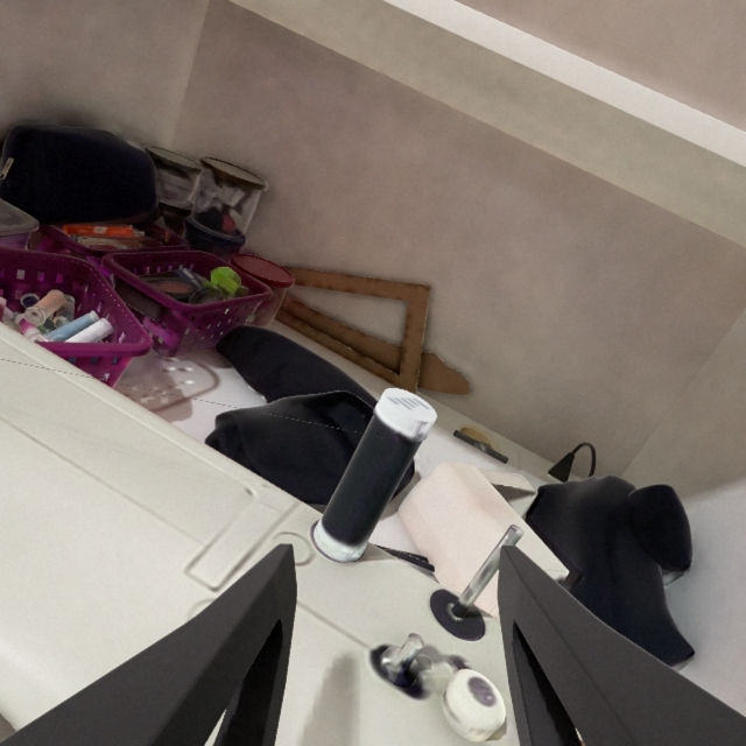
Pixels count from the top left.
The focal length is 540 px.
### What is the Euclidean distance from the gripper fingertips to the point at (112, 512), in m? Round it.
0.09 m.

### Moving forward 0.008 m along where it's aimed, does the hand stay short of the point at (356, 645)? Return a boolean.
True

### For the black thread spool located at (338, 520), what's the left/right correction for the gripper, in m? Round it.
Left by 0.02 m.

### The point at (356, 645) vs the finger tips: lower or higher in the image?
Lower.

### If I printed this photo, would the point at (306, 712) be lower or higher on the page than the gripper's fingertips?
Lower.

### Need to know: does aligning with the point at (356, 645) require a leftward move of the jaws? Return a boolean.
True

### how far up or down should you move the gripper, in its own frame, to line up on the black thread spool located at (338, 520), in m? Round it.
Down by 0.03 m.

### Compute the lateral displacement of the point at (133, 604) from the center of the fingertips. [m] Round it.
Left by 0.07 m.

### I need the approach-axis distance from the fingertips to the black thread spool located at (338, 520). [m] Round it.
0.05 m.

